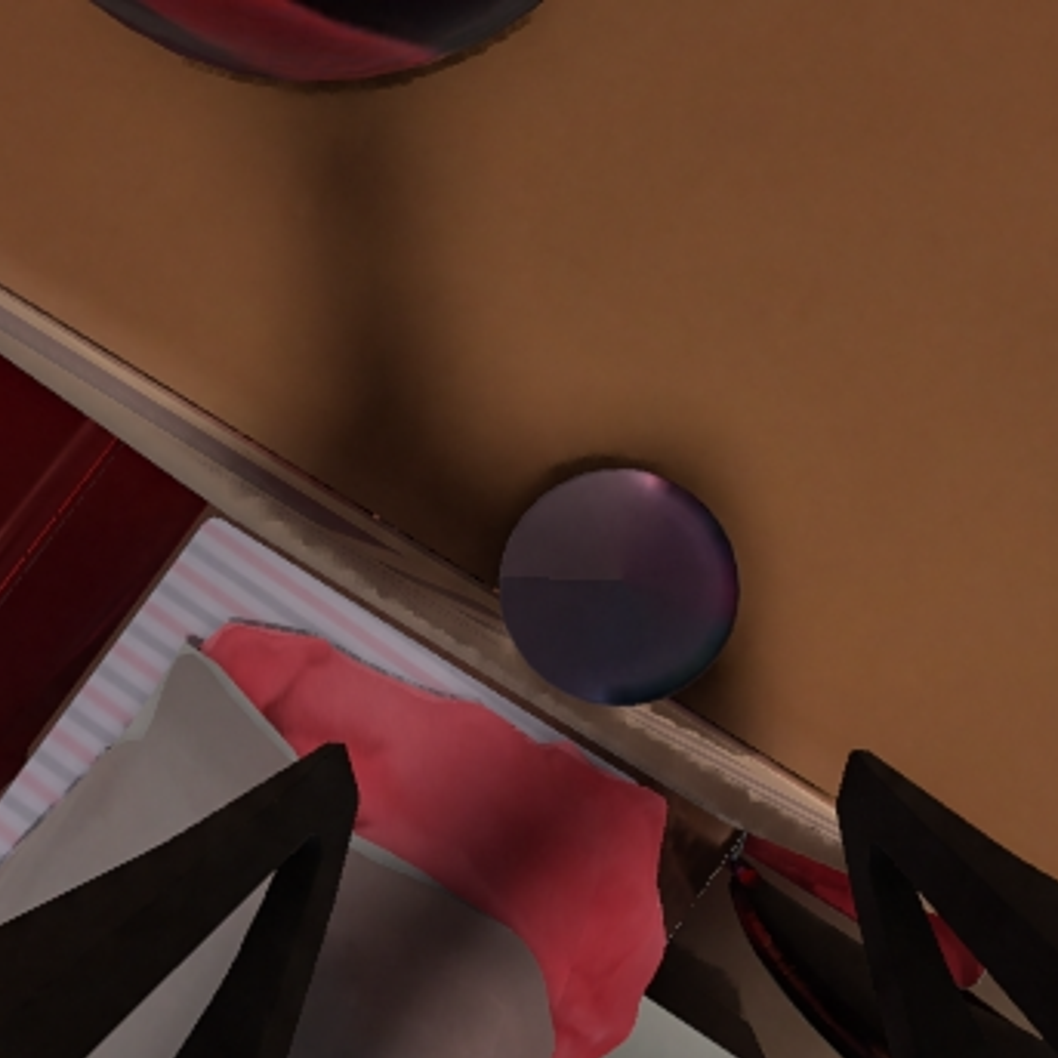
Q1. Can I get the width of the small round disc in millimeters? Format: JSON
A1. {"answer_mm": 54}

